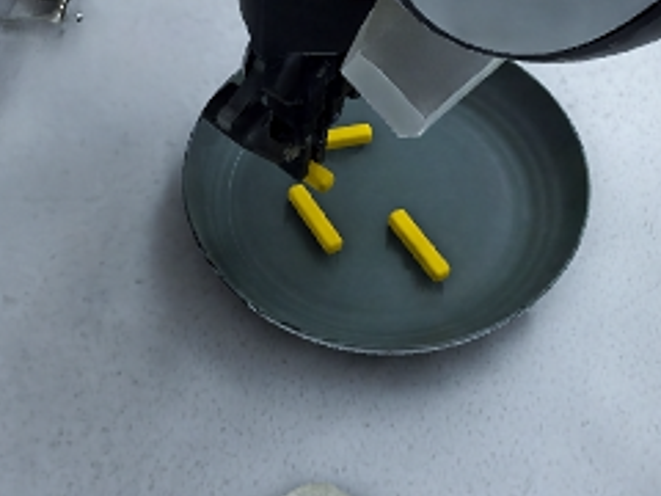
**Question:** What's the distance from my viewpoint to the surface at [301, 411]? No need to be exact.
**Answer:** 21 inches

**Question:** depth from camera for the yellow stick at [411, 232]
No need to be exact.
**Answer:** 22 inches

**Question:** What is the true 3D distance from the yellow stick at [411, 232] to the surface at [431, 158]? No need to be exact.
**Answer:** 3 inches

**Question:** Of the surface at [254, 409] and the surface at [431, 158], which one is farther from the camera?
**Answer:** the surface at [431, 158]

